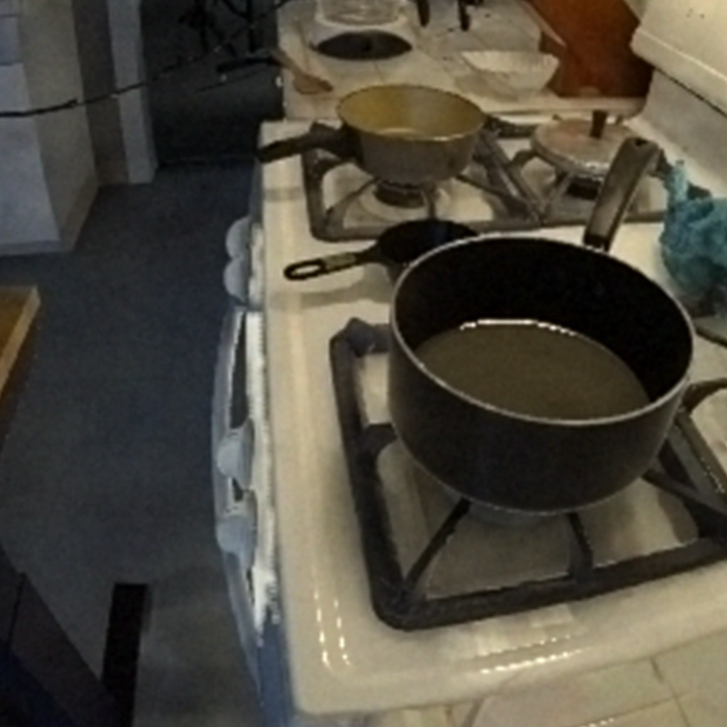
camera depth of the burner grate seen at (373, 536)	40.9 centimetres
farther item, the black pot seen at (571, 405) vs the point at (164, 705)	the point at (164, 705)
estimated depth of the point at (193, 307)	211.1 centimetres
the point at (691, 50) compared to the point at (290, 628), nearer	the point at (290, 628)
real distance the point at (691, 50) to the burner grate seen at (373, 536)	70.3 centimetres
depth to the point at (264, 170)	77.9 centimetres
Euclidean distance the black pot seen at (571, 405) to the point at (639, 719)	21.1 centimetres
